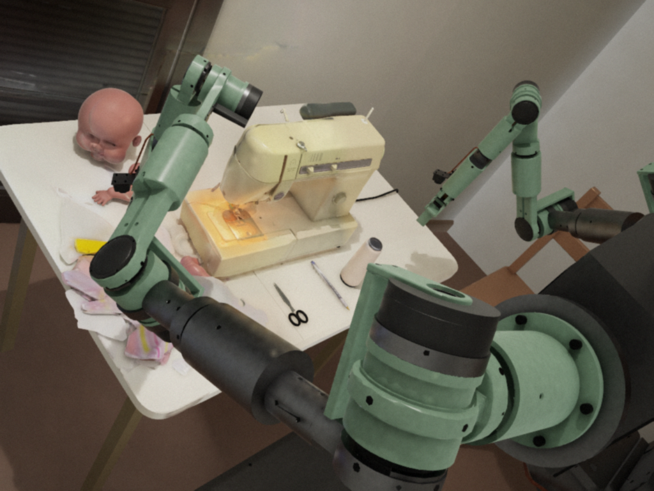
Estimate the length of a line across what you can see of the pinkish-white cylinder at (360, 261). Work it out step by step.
Physical span ≈ 13.3 cm
Opposite edges: (345, 284), (377, 238)
Span in the image = √((377 - 345)² + (284 - 238)²) = 56 px
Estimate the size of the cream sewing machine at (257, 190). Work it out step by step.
Physical span ≈ 43.6 cm
Opposite edges: (180, 211), (381, 158)
Span in the image = √((381 - 180)² + (211 - 158)²) = 208 px
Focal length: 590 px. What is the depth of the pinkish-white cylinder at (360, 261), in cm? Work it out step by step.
Distance = focal length × physical span / span in the image = 590 × 13.3 / 56 = 140.1 cm
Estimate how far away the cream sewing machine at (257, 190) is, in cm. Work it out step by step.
Distance = focal length × physical span / span in the image = 590 × 43.6 / 208 = 123.7 cm
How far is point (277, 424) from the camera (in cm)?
190.8
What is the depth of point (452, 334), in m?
0.394
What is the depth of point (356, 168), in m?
1.245
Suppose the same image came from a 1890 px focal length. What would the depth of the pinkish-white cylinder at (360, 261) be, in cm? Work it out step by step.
Distance = focal length × physical span / span in the image = 1890 × 13.3 / 56 = 448.9 cm
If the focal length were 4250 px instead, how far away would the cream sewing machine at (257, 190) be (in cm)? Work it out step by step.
Distance = focal length × physical span / span in the image = 4250 × 43.6 / 208 = 890.9 cm
